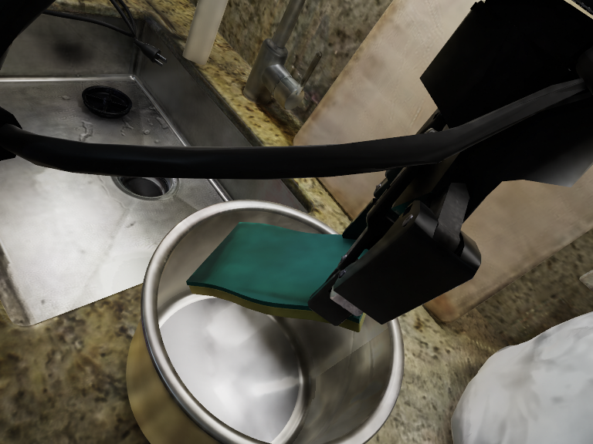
How far off is the spot at pixel (139, 249) from whoever took this picture? Answer in centimeters. Leave out the unit.
58.3
how far is it the spot at pixel (268, 42) to the black sink stopper located at (97, 99)
Answer in centimeters. Leave out the unit.
34.0
Give me the range from the camera to the white soap bottle located at (204, 25). Answer in centimeters. Leave out the unit.
64.5
Less than 100 centimetres between the lens and the faucet located at (265, 82)?
yes
Quick one: depth of the black sink stopper located at (97, 99)? Answer in centimeters. Leave out the unit.
71.8
